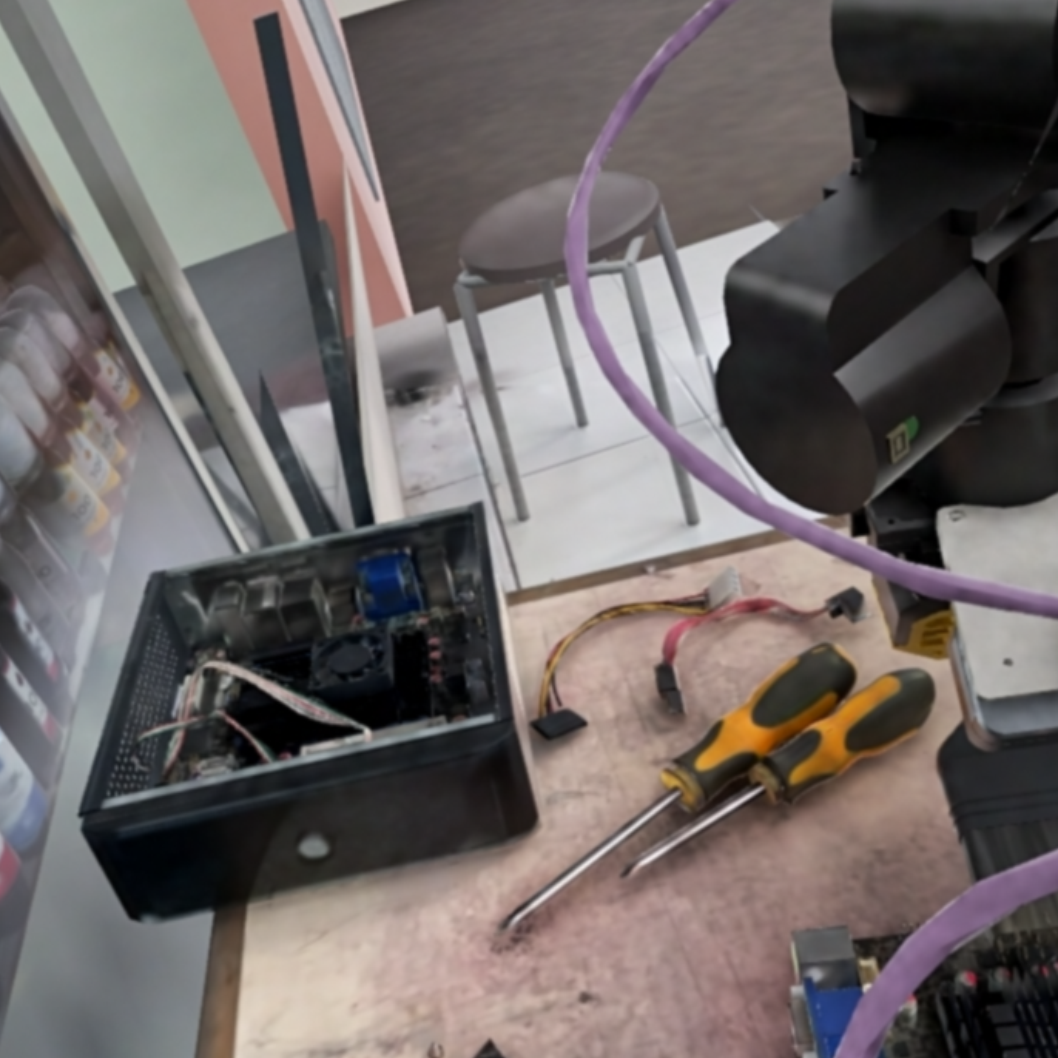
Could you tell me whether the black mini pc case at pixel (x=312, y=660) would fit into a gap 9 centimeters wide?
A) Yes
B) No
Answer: B
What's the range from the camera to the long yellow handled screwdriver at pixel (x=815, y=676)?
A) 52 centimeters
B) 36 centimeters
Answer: A
